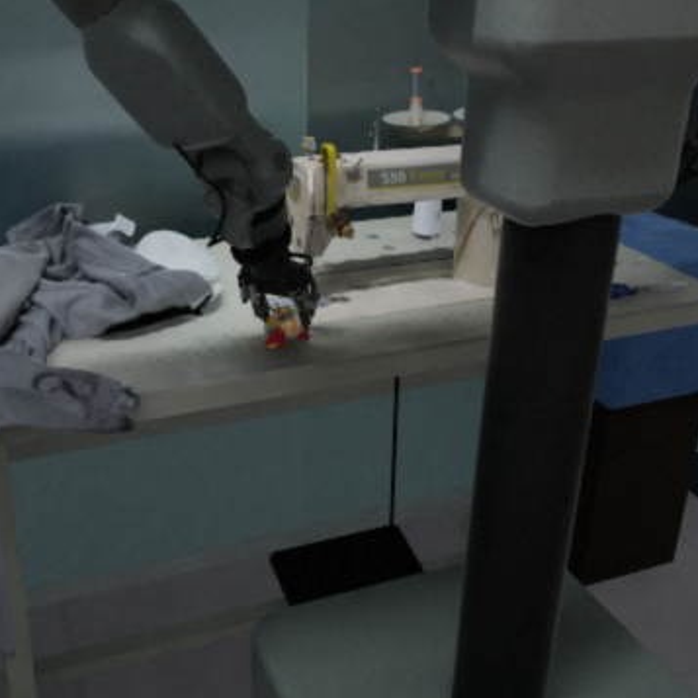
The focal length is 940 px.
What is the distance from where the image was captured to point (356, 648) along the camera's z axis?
1460mm

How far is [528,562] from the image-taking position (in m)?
1.20

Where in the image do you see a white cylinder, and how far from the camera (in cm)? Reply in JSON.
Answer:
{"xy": [423, 210], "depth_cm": 167.1}

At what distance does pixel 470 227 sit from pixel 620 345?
18.81 inches

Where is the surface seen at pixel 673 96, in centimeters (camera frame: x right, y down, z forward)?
(33.1, -25.8, 97.3)

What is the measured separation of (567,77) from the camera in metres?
0.90

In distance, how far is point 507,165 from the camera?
96.5 cm

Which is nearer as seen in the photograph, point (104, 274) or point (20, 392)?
point (20, 392)

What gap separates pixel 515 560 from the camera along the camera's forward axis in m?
1.20

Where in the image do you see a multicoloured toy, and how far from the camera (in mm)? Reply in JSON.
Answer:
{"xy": [284, 327], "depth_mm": 1238}

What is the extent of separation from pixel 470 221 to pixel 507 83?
53.5 cm

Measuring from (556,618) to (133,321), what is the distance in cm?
68.2

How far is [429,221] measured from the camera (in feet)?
5.50

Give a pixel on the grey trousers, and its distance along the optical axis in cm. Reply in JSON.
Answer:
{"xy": [45, 264], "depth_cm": 134.6}

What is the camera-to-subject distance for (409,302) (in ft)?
4.68

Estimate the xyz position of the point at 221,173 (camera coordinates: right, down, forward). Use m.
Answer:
(-0.135, -0.188, 0.993)

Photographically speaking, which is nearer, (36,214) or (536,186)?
(536,186)

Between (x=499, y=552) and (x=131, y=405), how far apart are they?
0.49m

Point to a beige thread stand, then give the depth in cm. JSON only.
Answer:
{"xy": [419, 128], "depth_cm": 169.6}

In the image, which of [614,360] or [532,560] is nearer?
[532,560]

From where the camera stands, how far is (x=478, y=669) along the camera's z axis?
50.86 inches
